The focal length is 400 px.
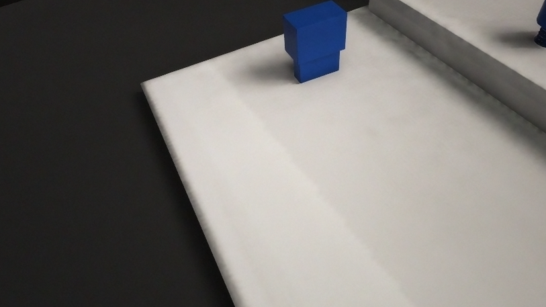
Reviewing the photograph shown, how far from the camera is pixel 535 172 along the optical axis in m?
0.124

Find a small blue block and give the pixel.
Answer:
[309,49]

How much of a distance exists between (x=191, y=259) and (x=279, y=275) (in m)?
0.029

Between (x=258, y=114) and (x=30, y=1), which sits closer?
(x=258, y=114)

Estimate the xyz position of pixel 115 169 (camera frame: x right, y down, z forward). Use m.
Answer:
(-0.058, 0.006, 0.146)

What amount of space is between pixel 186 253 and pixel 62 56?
140 mm

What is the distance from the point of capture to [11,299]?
0.115 meters

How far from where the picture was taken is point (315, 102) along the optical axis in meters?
0.153

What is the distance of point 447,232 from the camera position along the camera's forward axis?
112mm

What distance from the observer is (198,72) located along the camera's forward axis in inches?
6.76

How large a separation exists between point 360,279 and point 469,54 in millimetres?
96

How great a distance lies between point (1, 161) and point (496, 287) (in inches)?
6.75

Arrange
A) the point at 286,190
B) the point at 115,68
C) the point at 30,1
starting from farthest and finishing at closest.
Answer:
the point at 30,1 → the point at 115,68 → the point at 286,190

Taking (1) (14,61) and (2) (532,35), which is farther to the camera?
(1) (14,61)

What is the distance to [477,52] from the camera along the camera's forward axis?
0.146 meters

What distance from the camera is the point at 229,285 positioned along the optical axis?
0.348 ft

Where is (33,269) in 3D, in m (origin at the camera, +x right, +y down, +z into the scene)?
(-0.073, 0.035, 0.121)

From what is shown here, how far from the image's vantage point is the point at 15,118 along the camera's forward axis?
171mm
